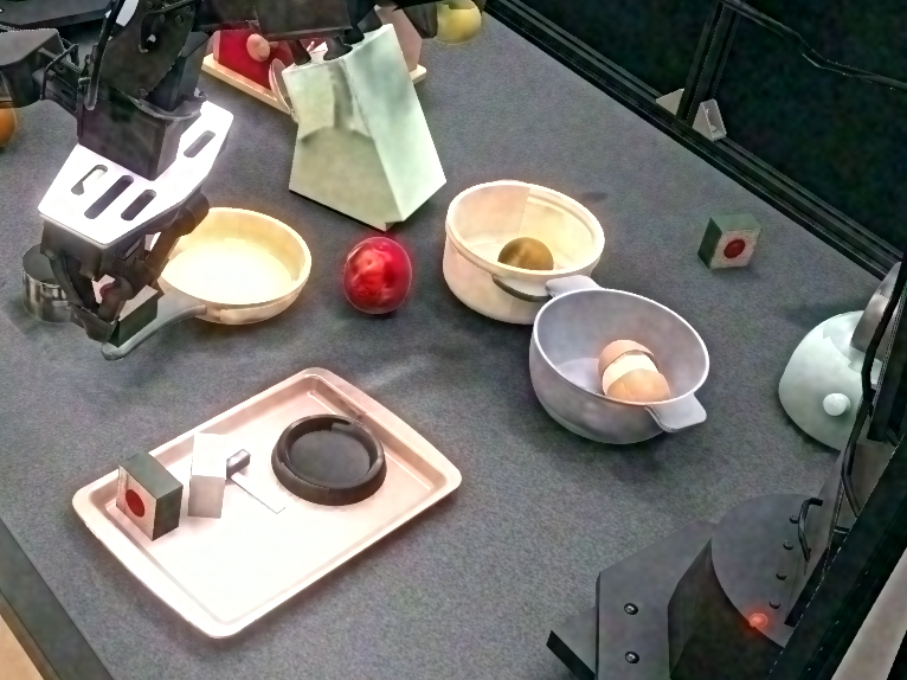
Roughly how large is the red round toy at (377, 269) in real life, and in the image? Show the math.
True size ~ 5.5 cm
Opposite edges: (377, 237), (377, 313)
Size in pixels = 313 - 237 = 76 px
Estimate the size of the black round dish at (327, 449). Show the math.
True size ~ 7.3 cm
Opposite edges: (271, 459), (386, 459)
Size in pixels = 386 - 271 = 115 px
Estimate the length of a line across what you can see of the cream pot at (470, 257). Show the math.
True size ~ 10.8 cm
Opposite edges: (446, 234), (591, 272)
Size in pixels = sqrt((591 - 446)**2 + (272 - 234)**2) = 150 px
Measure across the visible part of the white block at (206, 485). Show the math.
True size ~ 5.1 cm
Opposite edges: (204, 517), (211, 433)
Size in pixels = sqrt((211 - 204)**2 + (517 - 433)**2) = 84 px
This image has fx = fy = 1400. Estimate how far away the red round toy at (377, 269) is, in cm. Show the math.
Distance = focal length * true size / size in pixels = 1400 * 5.5 / 76 = 101.3 cm
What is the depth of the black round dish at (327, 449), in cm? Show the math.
Distance = focal length * true size / size in pixels = 1400 * 7.3 / 115 = 88.9 cm
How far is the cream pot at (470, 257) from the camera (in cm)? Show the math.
Distance = focal length * true size / size in pixels = 1400 * 10.8 / 150 = 100.8 cm
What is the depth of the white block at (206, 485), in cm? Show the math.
Distance = focal length * true size / size in pixels = 1400 * 5.1 / 84 = 85.0 cm
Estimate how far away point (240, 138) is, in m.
1.189
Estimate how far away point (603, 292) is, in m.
0.991
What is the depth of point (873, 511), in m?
0.280
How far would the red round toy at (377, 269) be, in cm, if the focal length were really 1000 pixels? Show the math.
Distance = focal length * true size / size in pixels = 1000 * 5.5 / 76 = 72.4 cm
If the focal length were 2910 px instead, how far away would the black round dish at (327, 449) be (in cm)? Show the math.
Distance = focal length * true size / size in pixels = 2910 * 7.3 / 115 = 184.7 cm
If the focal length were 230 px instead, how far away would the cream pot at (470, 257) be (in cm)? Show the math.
Distance = focal length * true size / size in pixels = 230 * 10.8 / 150 = 16.6 cm
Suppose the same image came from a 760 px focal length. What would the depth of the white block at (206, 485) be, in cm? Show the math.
Distance = focal length * true size / size in pixels = 760 * 5.1 / 84 = 46.1 cm
